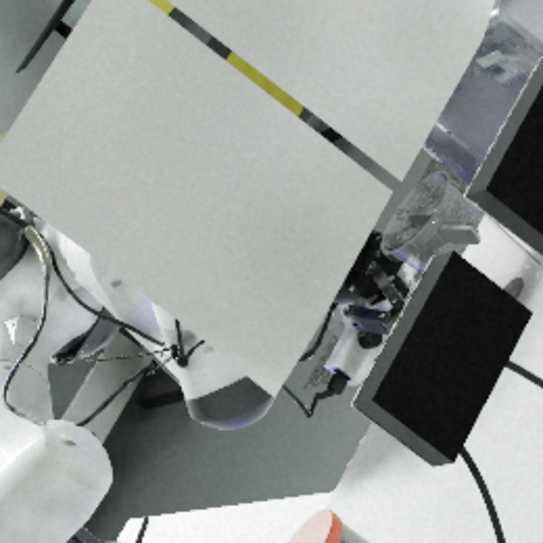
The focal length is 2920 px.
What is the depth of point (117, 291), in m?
3.110
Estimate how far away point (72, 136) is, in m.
2.229
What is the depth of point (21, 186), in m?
2.200
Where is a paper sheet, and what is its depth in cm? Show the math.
Pixel: (237, 176)
Edges: (46, 72), (336, 294)
Size in the image = √((336 - 46)² + (294 - 72)²) = 365 px
Actual size ≈ 29.1 cm
Distance = focal length × actual size / size in the image = 2920 × 29.1 / 365 = 232.8 cm
